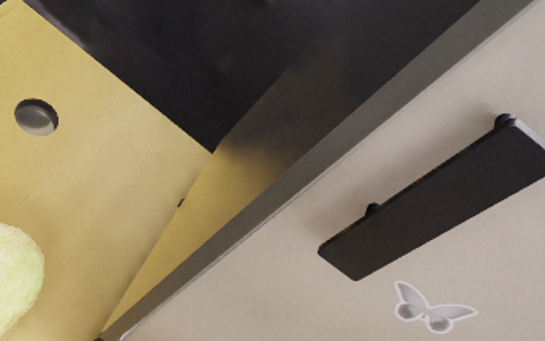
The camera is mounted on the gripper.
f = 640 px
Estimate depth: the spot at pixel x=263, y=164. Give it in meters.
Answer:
roughly 0.458 m
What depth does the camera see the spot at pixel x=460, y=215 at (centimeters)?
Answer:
roughly 31.2 cm
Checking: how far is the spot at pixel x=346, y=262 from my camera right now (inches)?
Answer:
roughly 14.3 in
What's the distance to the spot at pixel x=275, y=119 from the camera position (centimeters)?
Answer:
roughly 54.9 cm
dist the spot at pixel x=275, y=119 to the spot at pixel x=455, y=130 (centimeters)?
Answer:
roughly 24.3 cm
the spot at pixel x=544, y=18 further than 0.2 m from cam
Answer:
yes
